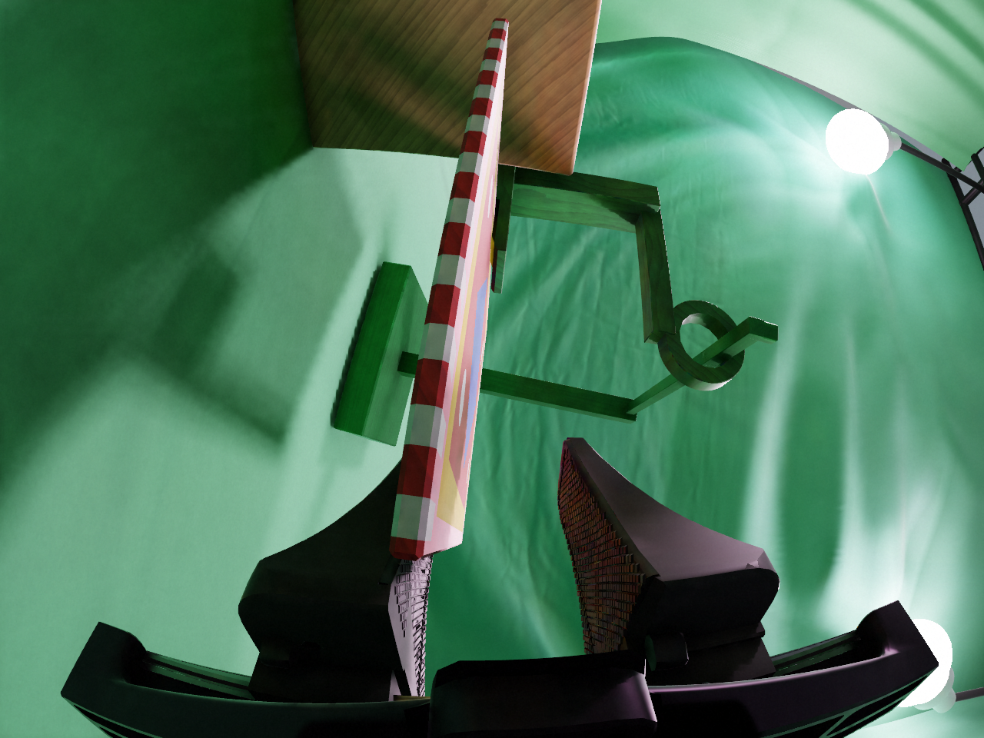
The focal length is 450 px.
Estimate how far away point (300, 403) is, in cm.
21.2
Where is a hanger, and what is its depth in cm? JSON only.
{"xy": [562, 196], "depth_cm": 17.3}
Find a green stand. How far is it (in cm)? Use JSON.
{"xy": [377, 400], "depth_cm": 26.8}
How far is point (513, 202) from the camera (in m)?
0.180
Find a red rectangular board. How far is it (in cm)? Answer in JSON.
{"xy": [428, 458], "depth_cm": 5.2}
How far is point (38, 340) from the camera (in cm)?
6.5
